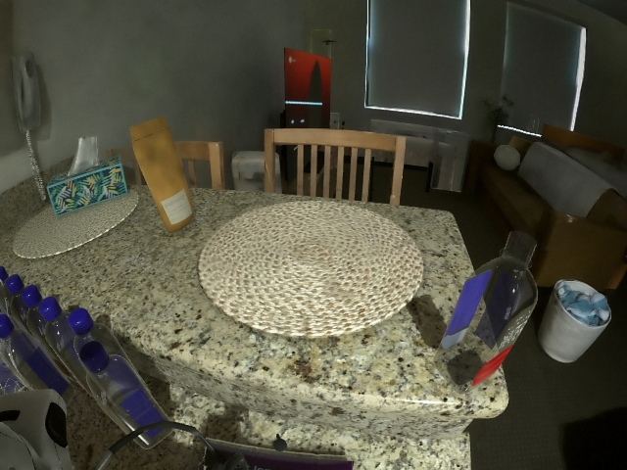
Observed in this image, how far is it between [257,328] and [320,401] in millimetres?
120

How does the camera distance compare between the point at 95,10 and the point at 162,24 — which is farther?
the point at 162,24

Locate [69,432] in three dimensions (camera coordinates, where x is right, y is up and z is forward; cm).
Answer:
(-37.0, -29.9, 29.2)

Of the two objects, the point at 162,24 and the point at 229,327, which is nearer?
the point at 229,327

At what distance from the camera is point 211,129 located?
1.734 metres

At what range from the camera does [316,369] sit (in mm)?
318

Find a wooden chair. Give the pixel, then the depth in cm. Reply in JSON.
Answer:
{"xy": [305, 138], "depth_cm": 98.8}

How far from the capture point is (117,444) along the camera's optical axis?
139mm

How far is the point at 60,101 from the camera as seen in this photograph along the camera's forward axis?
711 mm

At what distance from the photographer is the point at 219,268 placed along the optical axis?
1.538ft

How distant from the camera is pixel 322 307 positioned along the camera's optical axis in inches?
15.64

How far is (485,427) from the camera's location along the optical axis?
102.9cm

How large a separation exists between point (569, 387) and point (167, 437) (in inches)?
72.06

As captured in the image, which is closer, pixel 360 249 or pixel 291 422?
pixel 291 422

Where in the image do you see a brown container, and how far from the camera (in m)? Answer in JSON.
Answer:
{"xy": [169, 179], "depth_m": 0.547}

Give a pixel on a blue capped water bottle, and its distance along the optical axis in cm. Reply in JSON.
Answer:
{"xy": [111, 396], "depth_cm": 24.4}

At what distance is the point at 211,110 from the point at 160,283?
154.9 cm

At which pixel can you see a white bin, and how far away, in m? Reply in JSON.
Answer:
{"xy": [565, 307], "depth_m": 1.218}

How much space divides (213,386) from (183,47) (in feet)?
5.210

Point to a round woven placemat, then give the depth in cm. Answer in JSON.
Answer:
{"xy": [271, 257], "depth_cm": 49.8}

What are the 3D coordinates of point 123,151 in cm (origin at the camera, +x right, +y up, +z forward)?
(-65.5, 29.0, 89.9)

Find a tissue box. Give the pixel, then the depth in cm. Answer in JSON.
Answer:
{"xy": [74, 195], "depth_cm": 65.1}

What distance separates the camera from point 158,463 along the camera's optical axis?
29.0 cm
